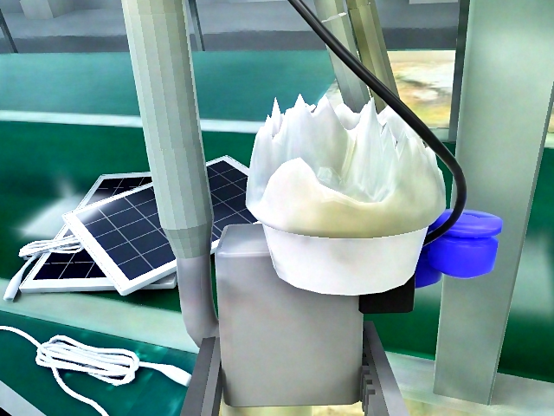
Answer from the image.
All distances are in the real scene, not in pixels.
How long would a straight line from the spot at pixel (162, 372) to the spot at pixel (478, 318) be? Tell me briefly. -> ~24.0 cm
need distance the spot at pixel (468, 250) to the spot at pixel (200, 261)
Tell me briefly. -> Approximately 7.9 cm.
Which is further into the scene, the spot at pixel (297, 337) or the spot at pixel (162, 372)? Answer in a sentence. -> The farther one is the spot at pixel (162, 372).
